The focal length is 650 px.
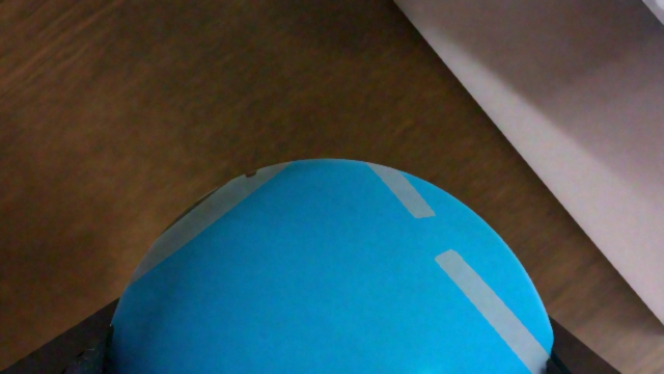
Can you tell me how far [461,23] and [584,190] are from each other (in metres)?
0.053

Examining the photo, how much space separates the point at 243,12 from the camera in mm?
199

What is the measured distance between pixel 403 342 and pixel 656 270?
0.400 feet

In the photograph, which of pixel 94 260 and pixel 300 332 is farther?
pixel 94 260

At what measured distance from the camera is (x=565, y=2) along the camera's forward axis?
0.109 meters

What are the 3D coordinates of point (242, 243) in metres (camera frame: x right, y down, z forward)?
(-0.010, 0.006, 0.070)

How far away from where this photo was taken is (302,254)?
2.64 inches

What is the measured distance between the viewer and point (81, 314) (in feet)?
0.648

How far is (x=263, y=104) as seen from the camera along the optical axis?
0.647 ft

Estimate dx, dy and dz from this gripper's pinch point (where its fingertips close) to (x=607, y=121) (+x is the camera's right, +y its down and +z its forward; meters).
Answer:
(0.053, -0.034, 0.027)

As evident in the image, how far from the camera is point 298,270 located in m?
0.066

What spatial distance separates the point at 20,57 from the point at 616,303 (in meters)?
0.195

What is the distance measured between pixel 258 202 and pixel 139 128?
136 mm

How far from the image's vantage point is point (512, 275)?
7.6cm

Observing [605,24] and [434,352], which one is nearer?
[434,352]

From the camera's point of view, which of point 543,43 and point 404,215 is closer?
point 404,215

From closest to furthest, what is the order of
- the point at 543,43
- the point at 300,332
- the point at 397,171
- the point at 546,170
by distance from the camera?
the point at 300,332 < the point at 397,171 < the point at 543,43 < the point at 546,170

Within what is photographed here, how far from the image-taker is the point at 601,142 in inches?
5.35

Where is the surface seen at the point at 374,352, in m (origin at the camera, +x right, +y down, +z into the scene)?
(0.004, 0.016, 0.062)

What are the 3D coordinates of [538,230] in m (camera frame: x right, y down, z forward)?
(0.061, 0.013, 0.191)

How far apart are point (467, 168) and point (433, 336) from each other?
0.441 ft

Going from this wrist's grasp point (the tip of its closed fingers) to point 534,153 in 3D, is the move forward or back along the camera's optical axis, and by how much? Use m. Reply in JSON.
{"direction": "forward", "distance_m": 0.079}

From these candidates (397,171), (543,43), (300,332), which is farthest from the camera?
(543,43)

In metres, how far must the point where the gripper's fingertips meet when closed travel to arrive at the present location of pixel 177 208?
0.110

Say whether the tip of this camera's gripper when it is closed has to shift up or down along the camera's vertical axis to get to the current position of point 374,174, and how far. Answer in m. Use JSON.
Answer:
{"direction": "up", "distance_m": 0.023}

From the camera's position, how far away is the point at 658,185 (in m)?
0.127

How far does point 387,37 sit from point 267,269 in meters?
0.142
